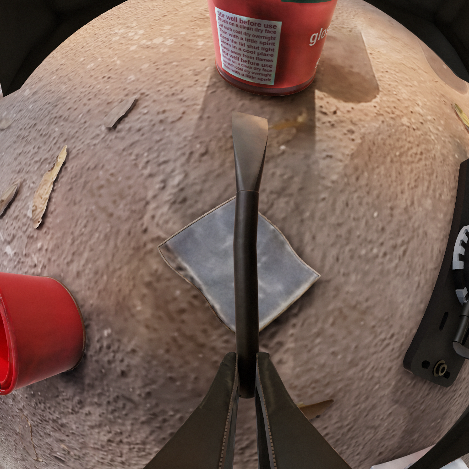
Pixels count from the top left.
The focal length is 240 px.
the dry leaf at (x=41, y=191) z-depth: 0.16 metres
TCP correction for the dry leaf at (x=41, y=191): 0.18 metres to the left, 0.06 metres up
